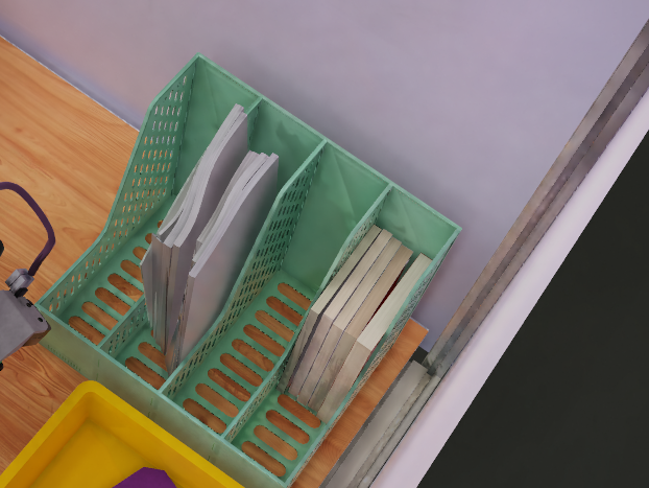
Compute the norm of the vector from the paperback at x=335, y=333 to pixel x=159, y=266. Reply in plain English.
The distance is about 19 centimeters.
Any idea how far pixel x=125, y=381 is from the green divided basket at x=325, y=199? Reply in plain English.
About 29 centimeters apart.
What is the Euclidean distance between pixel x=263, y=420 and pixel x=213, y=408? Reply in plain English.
I get 6 centimeters.
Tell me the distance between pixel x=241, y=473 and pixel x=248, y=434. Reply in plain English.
Estimated: 8 centimeters.
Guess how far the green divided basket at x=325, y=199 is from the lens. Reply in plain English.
133 centimeters or so.
